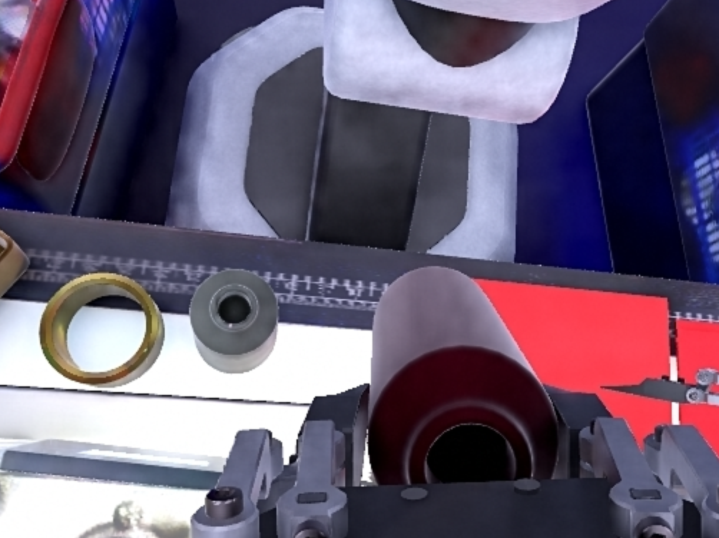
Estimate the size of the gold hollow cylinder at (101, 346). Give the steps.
Actual size ≈ 7.9 cm
Endpoints: (101, 273), (101, 387)
Size in the image = 387 − 273 = 114 px
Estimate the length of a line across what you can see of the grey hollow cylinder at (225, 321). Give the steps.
Actual size ≈ 5.2 cm
Endpoints: (190, 321), (277, 321)
Size in the image = 277 − 190 = 87 px
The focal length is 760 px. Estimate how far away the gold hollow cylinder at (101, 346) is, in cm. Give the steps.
Distance = focal length × actual size ÷ size in the image = 760 × 7.9 ÷ 114 = 52.7 cm
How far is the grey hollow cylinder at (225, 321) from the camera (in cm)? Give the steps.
Distance = focal length × actual size ÷ size in the image = 760 × 5.2 ÷ 87 = 45.4 cm
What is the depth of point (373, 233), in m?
0.970
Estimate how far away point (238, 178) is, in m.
1.030
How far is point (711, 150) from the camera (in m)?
1.083
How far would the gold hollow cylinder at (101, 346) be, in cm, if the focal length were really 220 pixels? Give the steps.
Distance = focal length × actual size ÷ size in the image = 220 × 7.9 ÷ 114 = 15.2 cm
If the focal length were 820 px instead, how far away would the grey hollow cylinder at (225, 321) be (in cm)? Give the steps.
Distance = focal length × actual size ÷ size in the image = 820 × 5.2 ÷ 87 = 49.0 cm
